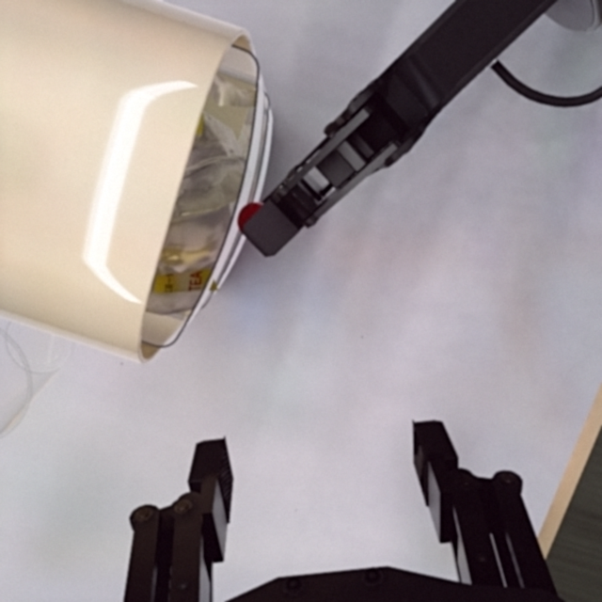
**Depth reading at the spot at (178, 590)?**
5.1 inches

**Depth reading at the spot at (162, 256)?**
10.5 inches

**Depth reading at the spot at (347, 186)?**
8.4 inches

**Depth reading at the spot at (12, 140)?**
7.0 inches

**Depth reading at the spot at (565, 13)?**
9.1 inches

**Depth reading at the spot at (115, 3)?**
7.3 inches

**what is distance of the spot at (118, 206) to the camera**
7.2 inches

**How much is the distance from the spot at (565, 13) to the spot at (347, 186)?**
4.4 inches

